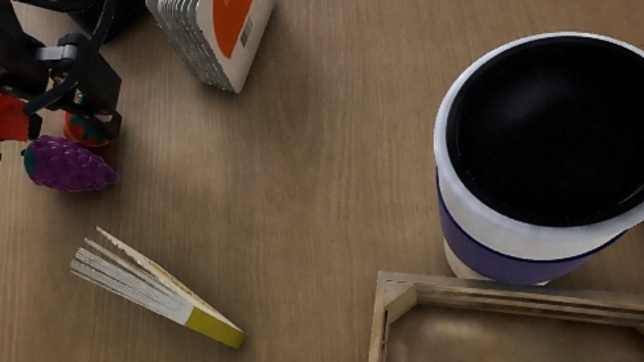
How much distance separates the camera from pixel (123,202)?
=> approximately 0.449 metres
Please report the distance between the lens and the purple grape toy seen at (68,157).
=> approximately 0.430 metres
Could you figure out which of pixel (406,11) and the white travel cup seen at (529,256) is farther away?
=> pixel (406,11)
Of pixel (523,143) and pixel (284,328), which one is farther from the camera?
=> pixel (284,328)
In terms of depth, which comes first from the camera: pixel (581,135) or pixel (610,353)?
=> pixel (581,135)
